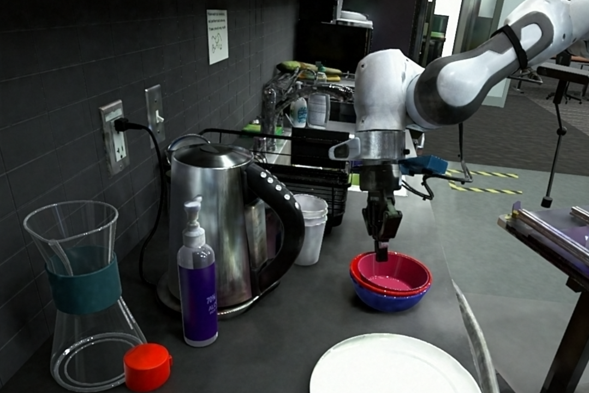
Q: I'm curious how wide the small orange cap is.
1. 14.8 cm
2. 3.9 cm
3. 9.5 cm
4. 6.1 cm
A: 4
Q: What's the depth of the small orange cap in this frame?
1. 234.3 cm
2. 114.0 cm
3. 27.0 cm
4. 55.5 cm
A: 4
